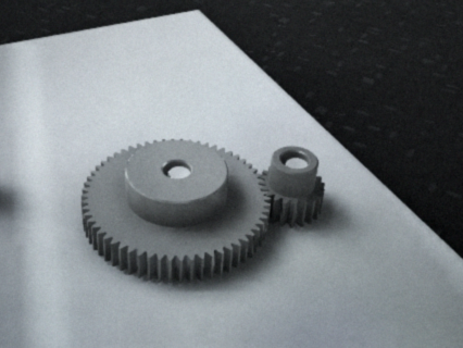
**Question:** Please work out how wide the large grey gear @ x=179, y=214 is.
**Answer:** Roughly 2.4 inches

